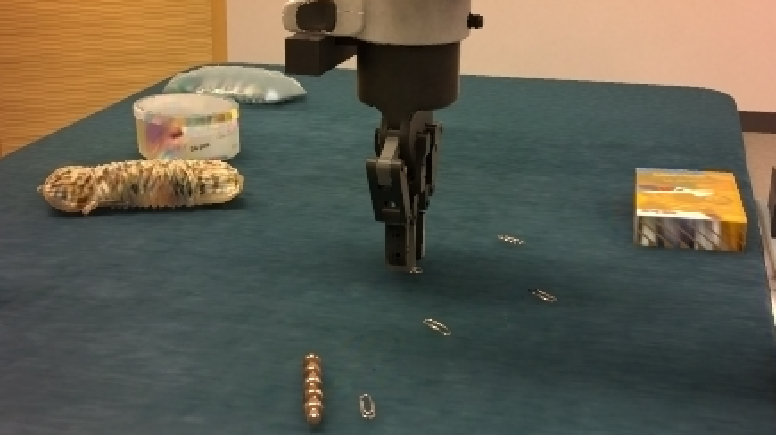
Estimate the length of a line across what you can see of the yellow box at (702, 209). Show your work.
Actual size ~ 8.8 cm
Endpoints: (635, 206), (743, 212)
Size in pixels = sqrt((743 - 635)**2 + (212 - 206)**2) = 108 px
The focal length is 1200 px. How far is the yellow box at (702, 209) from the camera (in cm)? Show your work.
Depth = focal length * actual size / size in pixels = 1200 * 8.8 / 108 = 97.8 cm
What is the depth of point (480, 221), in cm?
104.4
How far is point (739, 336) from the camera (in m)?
0.817
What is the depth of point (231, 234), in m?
0.999
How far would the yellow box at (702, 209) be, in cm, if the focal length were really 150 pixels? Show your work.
Depth = focal length * actual size / size in pixels = 150 * 8.8 / 108 = 12.2 cm
